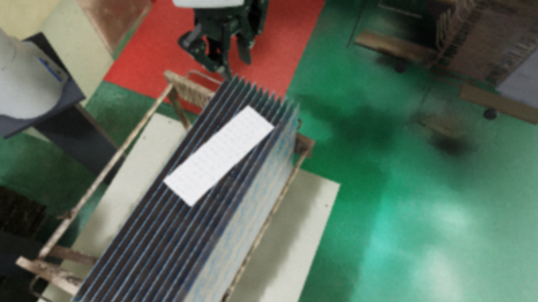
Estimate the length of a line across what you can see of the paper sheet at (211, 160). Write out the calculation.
Actual span ≈ 21.4 cm
Edge pixels: (176, 194), (260, 115)
Span in the image = √((260 − 176)² + (194 − 115)²) = 115 px
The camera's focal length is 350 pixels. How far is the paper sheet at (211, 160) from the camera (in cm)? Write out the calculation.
Distance = focal length × actual span / span in the image = 350 × 21.4 / 115 = 65.1 cm
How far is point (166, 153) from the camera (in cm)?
104.2
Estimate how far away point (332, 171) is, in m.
1.945
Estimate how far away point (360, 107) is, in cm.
209.8
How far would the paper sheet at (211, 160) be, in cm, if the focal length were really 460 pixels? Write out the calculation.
Distance = focal length × actual span / span in the image = 460 × 21.4 / 115 = 85.6 cm
